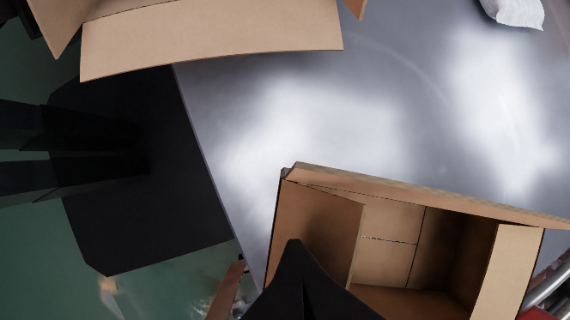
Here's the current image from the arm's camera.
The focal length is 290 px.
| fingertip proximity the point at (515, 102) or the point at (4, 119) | the point at (515, 102) |
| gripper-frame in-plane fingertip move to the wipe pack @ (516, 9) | right by 230 millimeters; up by 140 millimeters |
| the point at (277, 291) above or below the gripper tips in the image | below |
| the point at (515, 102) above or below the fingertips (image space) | above |
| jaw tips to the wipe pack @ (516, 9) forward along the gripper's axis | 149 millimeters |
